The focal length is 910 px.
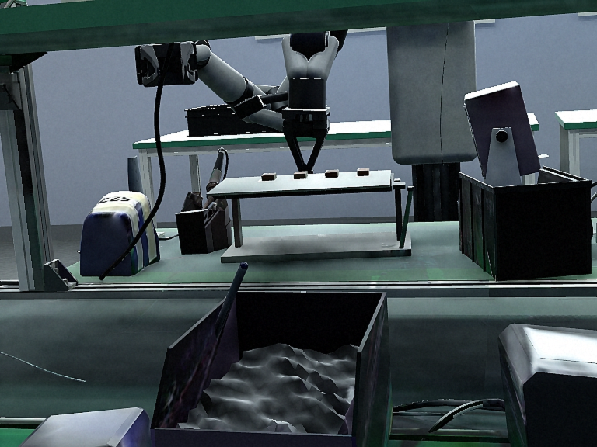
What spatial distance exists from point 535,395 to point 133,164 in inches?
44.50

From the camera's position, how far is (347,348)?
2.396 feet

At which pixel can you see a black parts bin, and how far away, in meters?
(490, 223), 1.205 meters

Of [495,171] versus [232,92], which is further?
[232,92]

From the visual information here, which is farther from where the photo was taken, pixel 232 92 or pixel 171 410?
pixel 232 92

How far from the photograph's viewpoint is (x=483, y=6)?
0.805m

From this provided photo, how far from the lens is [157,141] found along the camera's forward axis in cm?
126.5

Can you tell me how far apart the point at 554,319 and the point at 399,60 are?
32.89 inches

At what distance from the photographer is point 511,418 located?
0.658 m

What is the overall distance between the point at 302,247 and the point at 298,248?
0.013 m

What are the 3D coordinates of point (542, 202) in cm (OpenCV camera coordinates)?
(31.5, -2.8, 117.4)

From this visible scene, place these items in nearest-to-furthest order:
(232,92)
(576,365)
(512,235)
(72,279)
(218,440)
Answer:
(218,440) < (576,365) < (512,235) < (72,279) < (232,92)

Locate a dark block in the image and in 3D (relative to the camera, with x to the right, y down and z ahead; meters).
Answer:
[199, 236], at (-0.162, 0.021, 1.486)

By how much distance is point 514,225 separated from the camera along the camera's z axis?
3.860ft

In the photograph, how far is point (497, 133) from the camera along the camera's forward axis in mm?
1373

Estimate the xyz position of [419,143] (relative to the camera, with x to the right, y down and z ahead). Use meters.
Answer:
(0.237, -0.158, 1.784)

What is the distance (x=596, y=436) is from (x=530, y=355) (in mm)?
67

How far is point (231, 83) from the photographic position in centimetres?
175.5

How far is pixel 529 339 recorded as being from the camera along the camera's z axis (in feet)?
2.107
